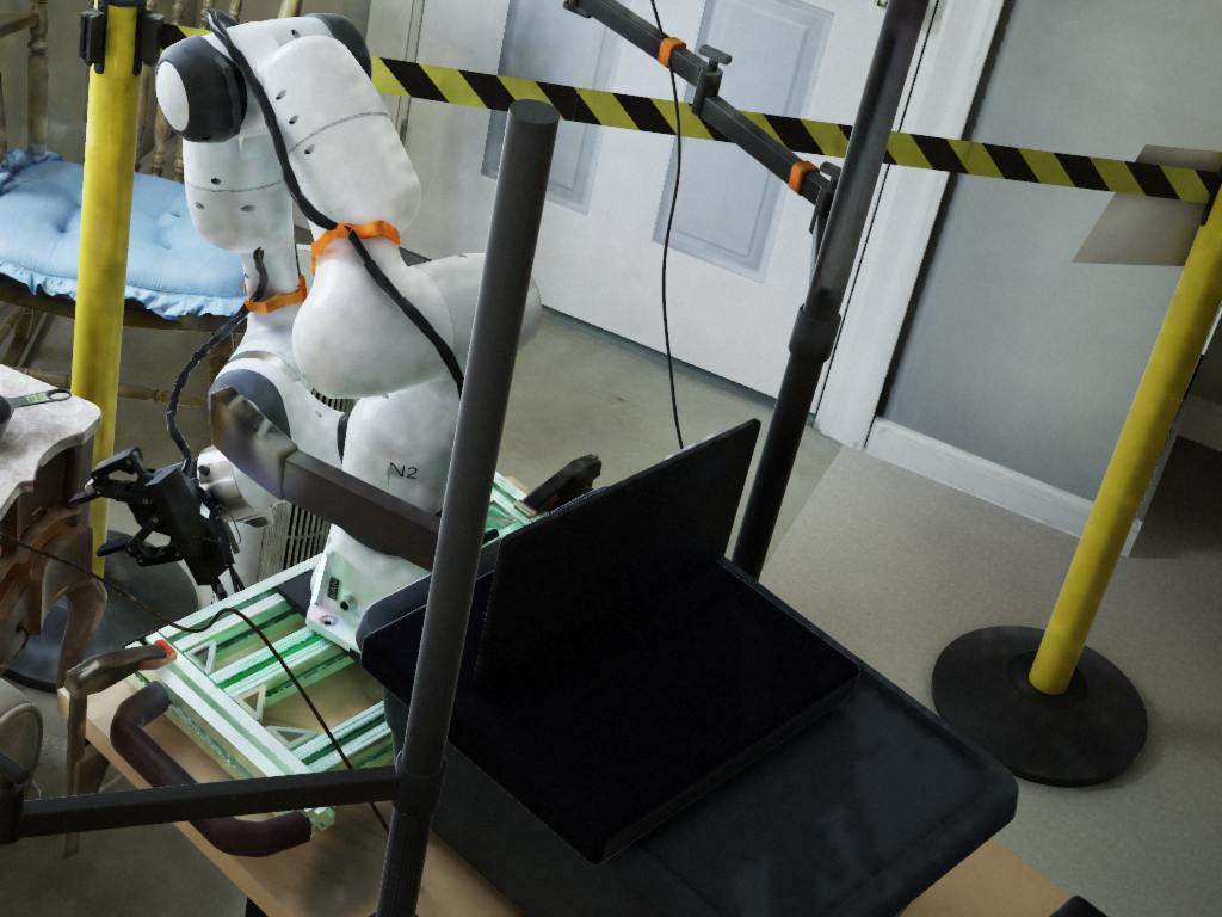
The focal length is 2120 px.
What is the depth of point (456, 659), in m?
1.66
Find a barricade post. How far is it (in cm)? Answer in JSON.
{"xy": [1051, 734], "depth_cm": 328.5}
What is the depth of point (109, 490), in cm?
242.3
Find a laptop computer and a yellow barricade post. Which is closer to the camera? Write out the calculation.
Laptop computer: at (629, 703), depth ≈ 181.9 cm
Yellow barricade post: at (102, 356), depth ≈ 286.8 cm
Comparison: 181.9 < 286.8
Closer to the camera: laptop computer
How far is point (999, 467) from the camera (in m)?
3.81
